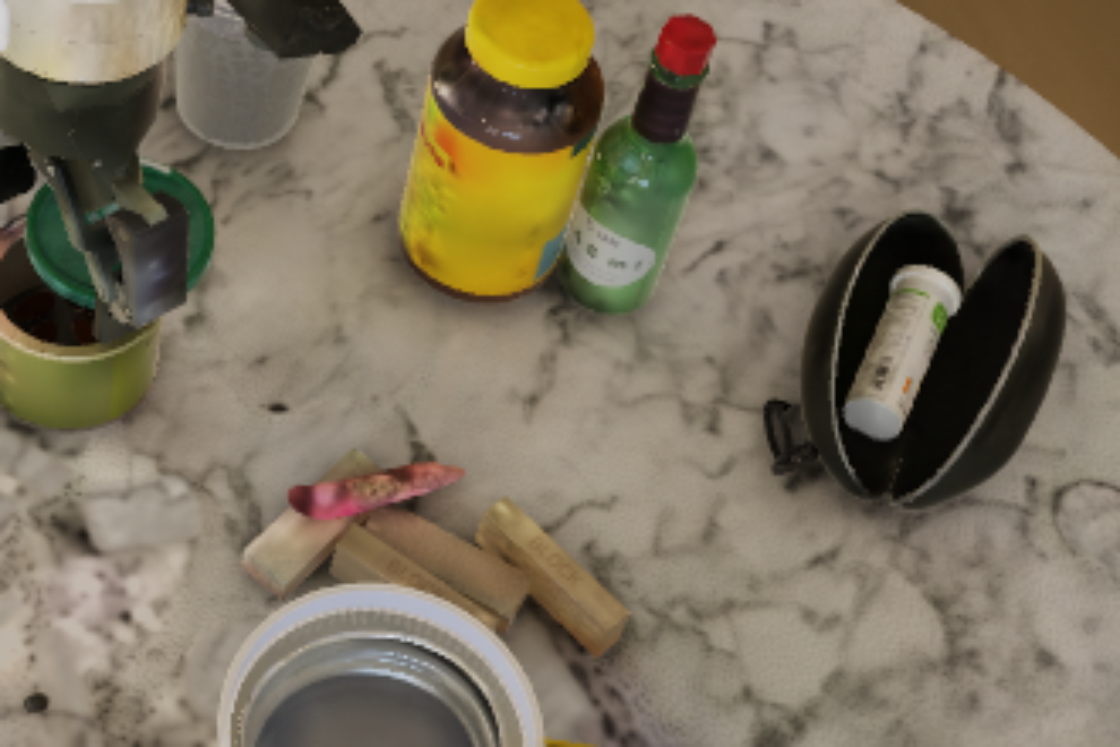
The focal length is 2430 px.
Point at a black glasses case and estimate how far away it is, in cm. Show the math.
Location: (941, 446)
Opposite edges: (811, 310), (1031, 420)
Size in the image = √((1031 − 811)² + (420 − 310)²) = 246 px
Physical size ≈ 10.8 cm
Depth = focal length × physical size ÷ size in the image = 2430 × 10.8 ÷ 246 = 106.7 cm
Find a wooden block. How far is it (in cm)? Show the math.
Location: (595, 636)
Opposite edges: (485, 512), (617, 639)
Size in the image = √((617 − 485)² + (639 − 512)²) = 183 px
Physical size ≈ 7.8 cm
Depth = focal length × physical size ÷ size in the image = 2430 × 7.8 ÷ 183 = 103.6 cm
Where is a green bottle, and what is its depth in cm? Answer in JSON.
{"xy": [629, 249], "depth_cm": 113.7}
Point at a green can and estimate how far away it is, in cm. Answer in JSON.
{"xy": [113, 375], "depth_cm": 108.3}
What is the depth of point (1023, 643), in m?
1.082
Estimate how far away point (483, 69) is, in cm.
108.4
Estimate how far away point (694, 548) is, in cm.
109.9
